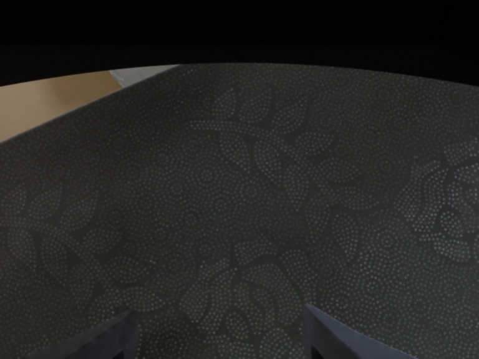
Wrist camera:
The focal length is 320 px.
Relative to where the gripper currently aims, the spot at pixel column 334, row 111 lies 7.8 centimeters to the right and 7.8 centimeters up.
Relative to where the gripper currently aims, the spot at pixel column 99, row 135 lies 9.5 centimeters to the left and 6.1 centimeters up.
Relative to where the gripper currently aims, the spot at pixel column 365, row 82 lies 10.2 centimeters to the right and 9.9 centimeters up.
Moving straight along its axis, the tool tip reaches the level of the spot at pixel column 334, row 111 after 13.4 centimeters.
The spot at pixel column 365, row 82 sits 23.6 centimeters from the camera.
